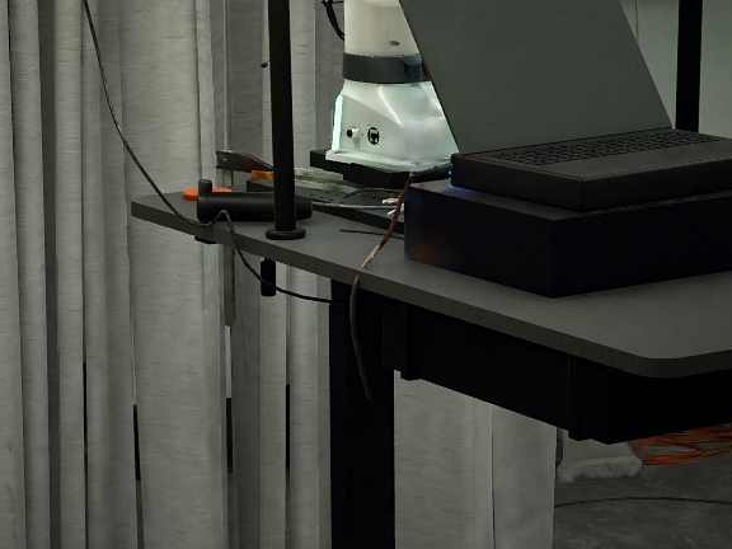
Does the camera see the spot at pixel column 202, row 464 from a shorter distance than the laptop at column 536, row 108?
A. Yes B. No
B
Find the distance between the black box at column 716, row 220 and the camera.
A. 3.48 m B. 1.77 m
A
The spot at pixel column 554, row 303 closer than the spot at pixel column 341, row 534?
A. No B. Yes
B
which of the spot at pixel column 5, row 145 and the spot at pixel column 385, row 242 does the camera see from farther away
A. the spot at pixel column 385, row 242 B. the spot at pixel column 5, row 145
B
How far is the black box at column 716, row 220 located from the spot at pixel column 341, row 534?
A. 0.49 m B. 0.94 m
B
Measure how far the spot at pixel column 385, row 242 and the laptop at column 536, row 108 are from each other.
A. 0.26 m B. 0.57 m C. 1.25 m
A
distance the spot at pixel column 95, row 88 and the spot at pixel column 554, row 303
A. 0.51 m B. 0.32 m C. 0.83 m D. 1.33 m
D
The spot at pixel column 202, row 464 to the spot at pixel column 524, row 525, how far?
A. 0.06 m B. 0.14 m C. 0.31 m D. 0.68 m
D
